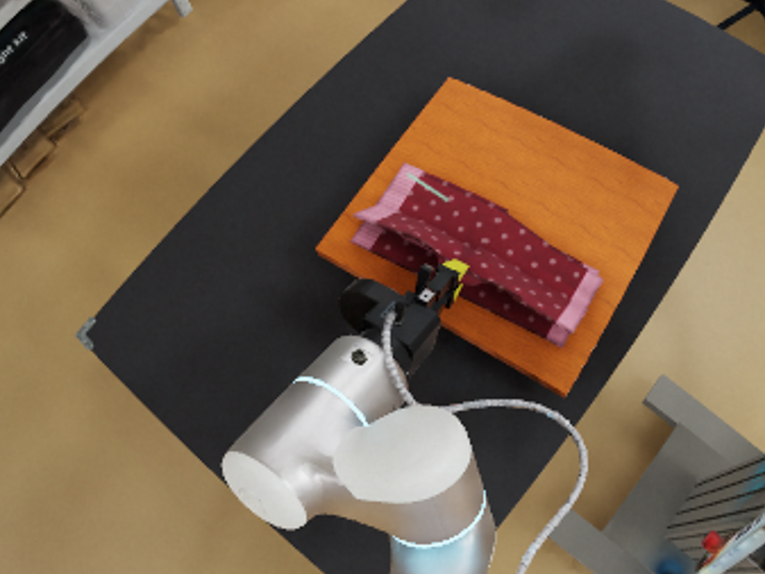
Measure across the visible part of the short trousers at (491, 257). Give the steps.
Physical size ≈ 31.8 cm
Opposite edges: (379, 200), (587, 305)
Size in the image = √((587 − 379)² + (305 − 200)²) = 233 px
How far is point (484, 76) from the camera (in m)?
1.037
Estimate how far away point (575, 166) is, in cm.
86.6
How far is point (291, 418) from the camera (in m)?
0.576
